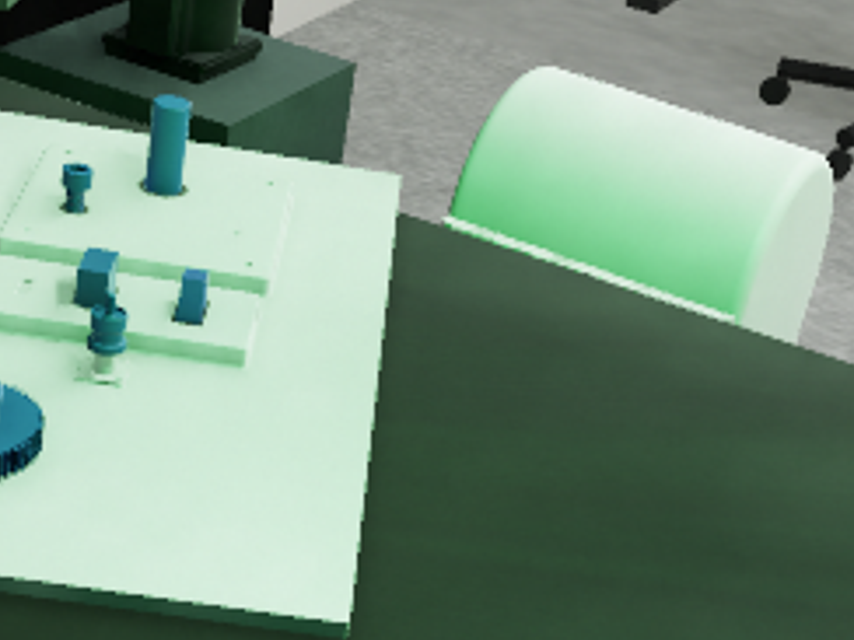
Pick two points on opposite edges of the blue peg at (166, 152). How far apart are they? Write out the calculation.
True size: about 4.4 cm
Edges: (162, 195), (172, 95)
Size in the image = sqrt((172 - 162)^2 + (195 - 95)^2) = 100 px
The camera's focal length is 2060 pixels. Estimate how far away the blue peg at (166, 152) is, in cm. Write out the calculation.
Distance = focal length * true size / size in the image = 2060 * 4.4 / 100 = 90.6 cm
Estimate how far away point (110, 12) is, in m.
1.153
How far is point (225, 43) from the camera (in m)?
1.092
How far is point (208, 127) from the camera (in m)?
1.036
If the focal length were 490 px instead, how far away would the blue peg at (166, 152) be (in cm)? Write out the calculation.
Distance = focal length * true size / size in the image = 490 * 4.4 / 100 = 21.6 cm
